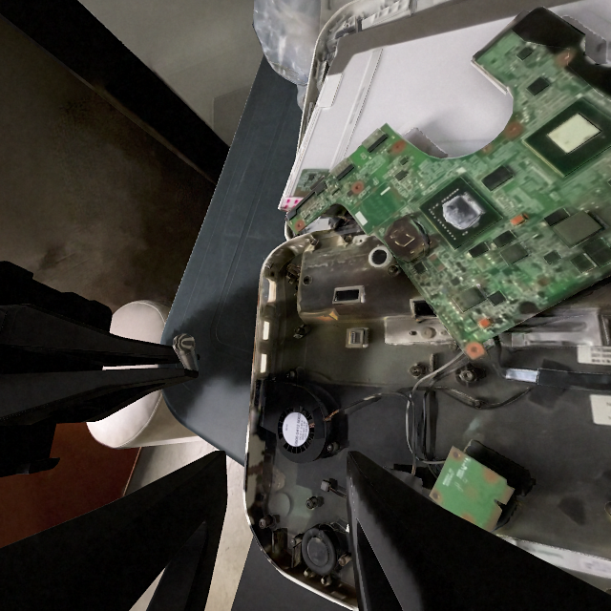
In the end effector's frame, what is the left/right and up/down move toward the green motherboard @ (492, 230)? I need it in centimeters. Right: 9.6 cm / up: 6.7 cm
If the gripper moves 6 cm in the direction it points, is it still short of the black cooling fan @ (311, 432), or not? Yes
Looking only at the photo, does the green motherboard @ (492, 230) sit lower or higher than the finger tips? Higher
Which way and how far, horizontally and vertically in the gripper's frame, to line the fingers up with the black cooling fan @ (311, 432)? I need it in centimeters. Right: 0.8 cm / down: 5.5 cm
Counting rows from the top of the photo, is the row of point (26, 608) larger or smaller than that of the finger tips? Larger
